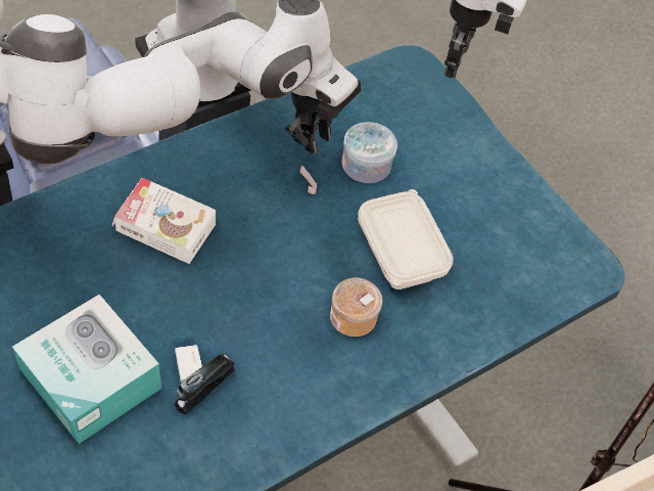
distance from camera to the light stand seen at (604, 457)?
Answer: 1.99 m.
Along the viewing direction, how far away is the jar seen at (341, 326)?
Answer: 1.98 m.
Can you tell how far point (59, 348) is from the camera?
Answer: 1.84 m.
